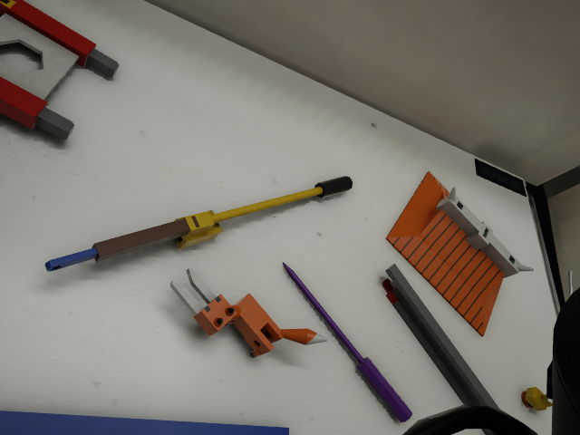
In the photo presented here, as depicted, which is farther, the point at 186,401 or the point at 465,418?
the point at 186,401

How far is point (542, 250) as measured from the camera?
29.97 inches

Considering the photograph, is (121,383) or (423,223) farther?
(423,223)

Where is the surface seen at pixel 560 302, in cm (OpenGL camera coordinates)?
(65.9, -20.6, -116.6)

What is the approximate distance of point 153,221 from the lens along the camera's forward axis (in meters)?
0.419

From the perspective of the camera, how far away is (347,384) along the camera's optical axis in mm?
449

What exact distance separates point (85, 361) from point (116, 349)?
23 millimetres

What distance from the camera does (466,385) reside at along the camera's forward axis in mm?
506

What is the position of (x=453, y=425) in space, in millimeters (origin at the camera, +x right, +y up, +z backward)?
(31, -40, -91)

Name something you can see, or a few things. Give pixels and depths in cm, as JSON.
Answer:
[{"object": "rail", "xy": [429, 332], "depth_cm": 50.9}, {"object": "purple stick", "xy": [397, 406], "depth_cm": 44.9}, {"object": "pole", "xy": [207, 221], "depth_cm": 40.9}, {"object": "fox", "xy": [253, 325], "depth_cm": 39.0}, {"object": "duck", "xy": [532, 398], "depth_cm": 54.5}, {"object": "roof", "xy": [464, 247], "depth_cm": 57.4}]

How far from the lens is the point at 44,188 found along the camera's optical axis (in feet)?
1.260

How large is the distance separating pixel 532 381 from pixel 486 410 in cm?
57.3

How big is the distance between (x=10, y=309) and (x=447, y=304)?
445 millimetres

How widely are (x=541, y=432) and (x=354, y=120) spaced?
43.3 centimetres

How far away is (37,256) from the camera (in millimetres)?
360

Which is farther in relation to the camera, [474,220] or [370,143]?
[370,143]

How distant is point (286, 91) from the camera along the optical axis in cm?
57.8

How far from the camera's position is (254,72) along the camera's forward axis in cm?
56.3
